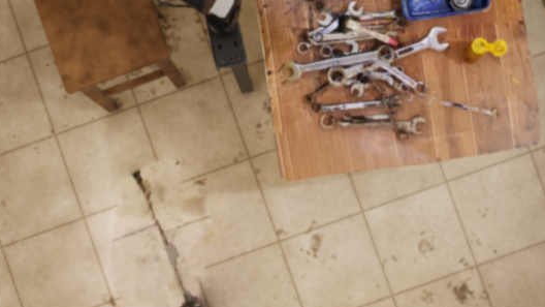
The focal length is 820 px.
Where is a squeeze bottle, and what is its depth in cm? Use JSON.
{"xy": [474, 52], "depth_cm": 193.8}
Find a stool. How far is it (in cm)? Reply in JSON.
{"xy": [108, 23], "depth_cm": 232.7}
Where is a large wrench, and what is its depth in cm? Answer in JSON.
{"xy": [404, 51], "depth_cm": 201.7}
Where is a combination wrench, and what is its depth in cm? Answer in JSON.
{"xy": [393, 72], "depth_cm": 202.0}
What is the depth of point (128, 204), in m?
2.78
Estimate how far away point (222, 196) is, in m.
2.77
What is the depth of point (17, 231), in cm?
278.5
